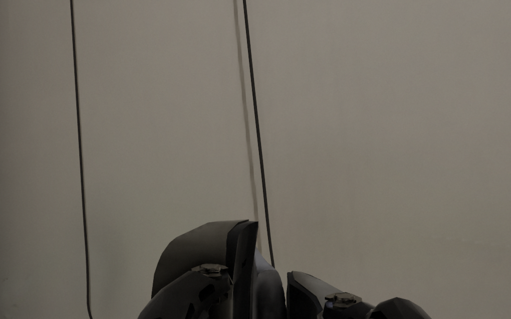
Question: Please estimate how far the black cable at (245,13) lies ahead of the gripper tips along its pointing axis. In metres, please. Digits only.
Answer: 0.328

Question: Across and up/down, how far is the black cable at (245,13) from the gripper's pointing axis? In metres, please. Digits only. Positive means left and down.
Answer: (0.017, -0.176)

